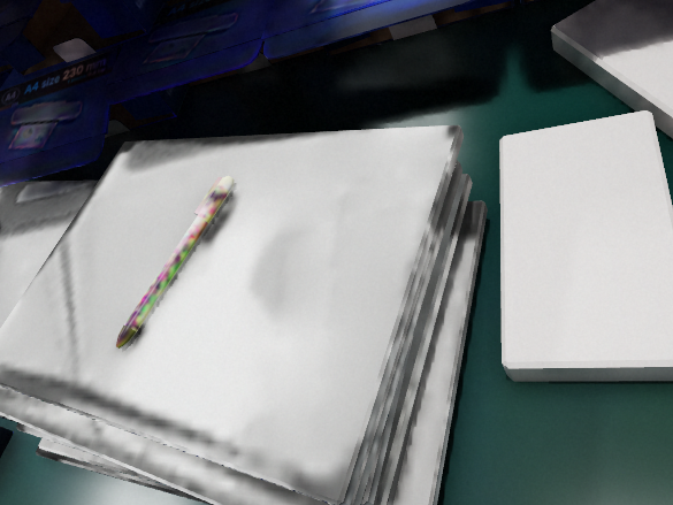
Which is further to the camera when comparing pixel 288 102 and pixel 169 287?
pixel 288 102

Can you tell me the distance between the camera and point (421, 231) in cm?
20.3

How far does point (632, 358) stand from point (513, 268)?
2.16 inches

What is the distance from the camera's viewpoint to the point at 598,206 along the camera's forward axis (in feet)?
0.751

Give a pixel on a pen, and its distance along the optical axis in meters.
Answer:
(203, 216), 0.249 meters

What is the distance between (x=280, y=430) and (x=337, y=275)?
58 millimetres

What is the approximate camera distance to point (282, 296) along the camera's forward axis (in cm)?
21.2

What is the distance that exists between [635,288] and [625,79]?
111 millimetres

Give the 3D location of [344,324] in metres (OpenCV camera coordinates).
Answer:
(0.003, 0.025, 0.194)

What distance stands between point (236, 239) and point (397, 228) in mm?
73

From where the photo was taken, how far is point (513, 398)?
8.51 inches

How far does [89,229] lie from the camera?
0.291 metres

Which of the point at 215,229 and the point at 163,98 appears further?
the point at 163,98

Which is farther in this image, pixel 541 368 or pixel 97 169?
pixel 97 169

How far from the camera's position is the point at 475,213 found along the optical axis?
0.253m

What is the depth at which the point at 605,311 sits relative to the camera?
20.4cm

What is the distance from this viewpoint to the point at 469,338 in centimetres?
23.7

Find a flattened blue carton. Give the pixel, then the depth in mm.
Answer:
[28, 128], 403 mm

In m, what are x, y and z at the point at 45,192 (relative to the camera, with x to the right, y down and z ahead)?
(-0.212, -0.044, 0.405)
